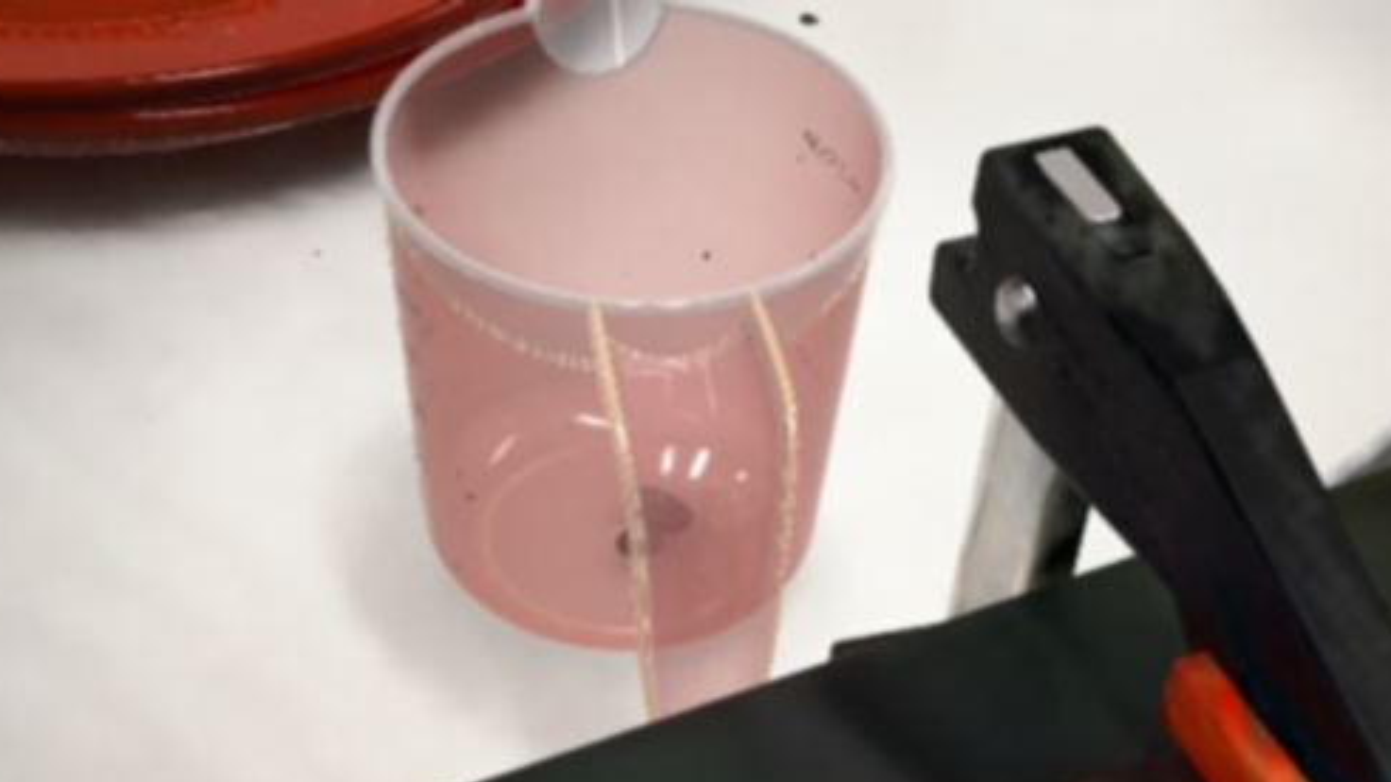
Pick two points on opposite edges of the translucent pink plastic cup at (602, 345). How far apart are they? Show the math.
Actual span ≈ 7.3 cm
Edge pixels: (396, 299), (840, 400)
Span in pixels = sqrt((840 - 396)^2 + (400 - 299)^2) = 455 px
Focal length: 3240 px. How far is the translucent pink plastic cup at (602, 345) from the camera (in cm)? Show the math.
Distance = focal length * actual span / span in pixels = 3240 * 7.3 / 455 = 52.0 cm
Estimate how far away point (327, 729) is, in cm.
53.5
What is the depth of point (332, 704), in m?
0.54
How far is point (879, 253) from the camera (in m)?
0.63
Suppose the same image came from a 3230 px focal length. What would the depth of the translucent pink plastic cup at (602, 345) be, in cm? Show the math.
Distance = focal length * actual span / span in pixels = 3230 * 7.3 / 455 = 51.8 cm
